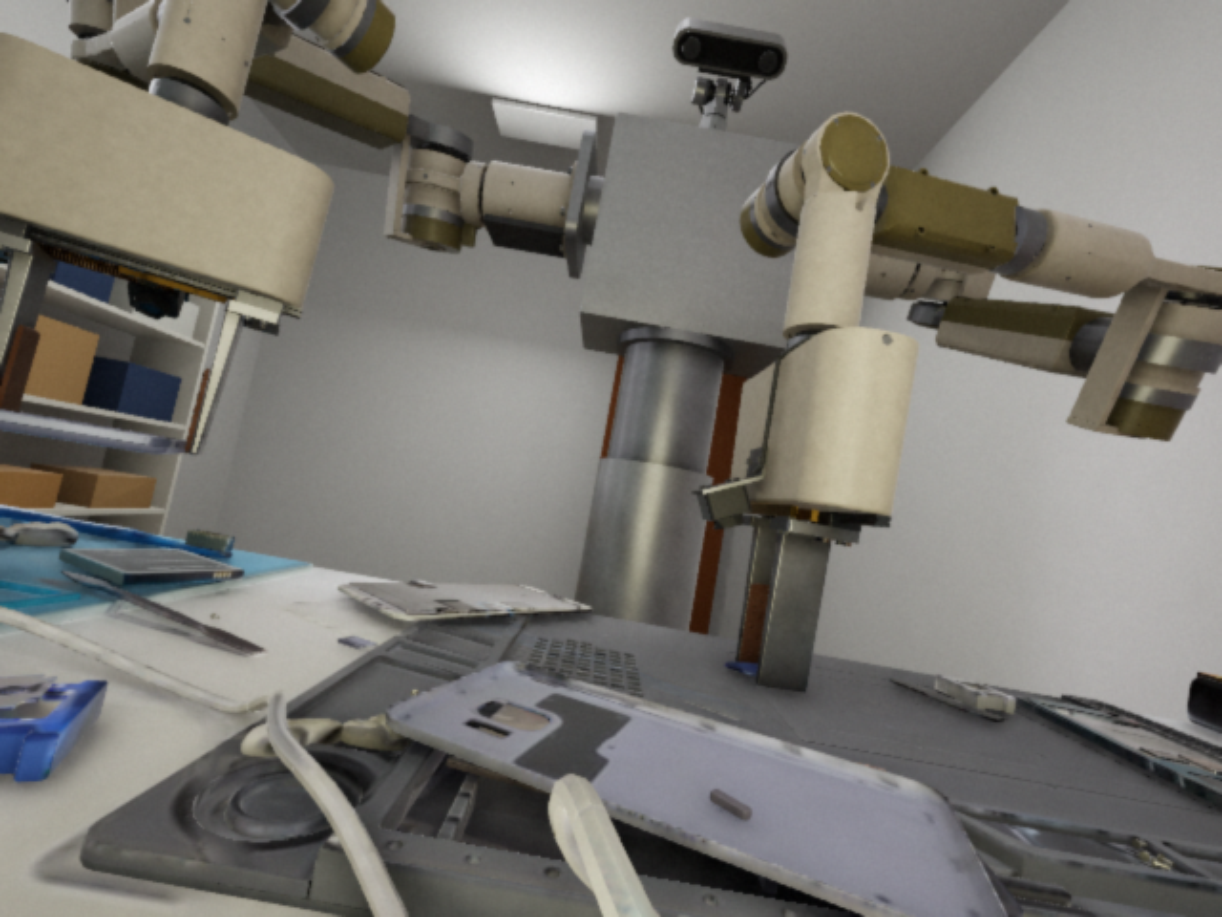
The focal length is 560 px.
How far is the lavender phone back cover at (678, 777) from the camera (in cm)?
13.7
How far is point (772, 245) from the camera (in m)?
0.405
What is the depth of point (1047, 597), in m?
1.517
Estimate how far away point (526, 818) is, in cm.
13.7
